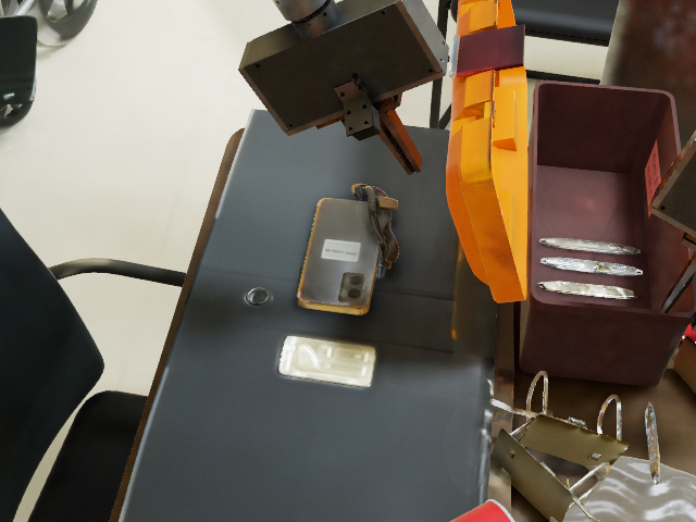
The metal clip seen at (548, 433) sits 3.5 ft from the camera.
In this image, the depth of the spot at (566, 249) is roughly 4.2 ft.
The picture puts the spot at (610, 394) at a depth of 3.8 ft.
